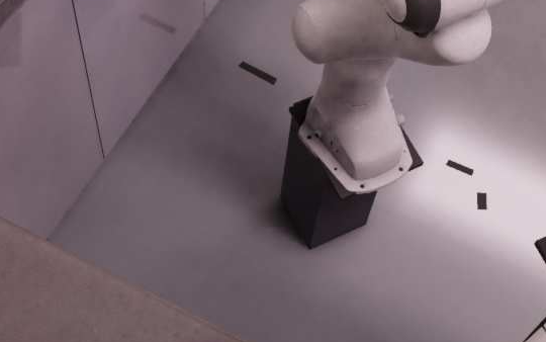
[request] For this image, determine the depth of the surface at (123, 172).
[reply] approx. 222 centimetres
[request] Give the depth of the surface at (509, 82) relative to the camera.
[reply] approx. 238 centimetres
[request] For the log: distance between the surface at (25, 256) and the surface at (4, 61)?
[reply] approx. 38 centimetres
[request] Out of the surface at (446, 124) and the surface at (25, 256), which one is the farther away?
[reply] the surface at (446, 124)
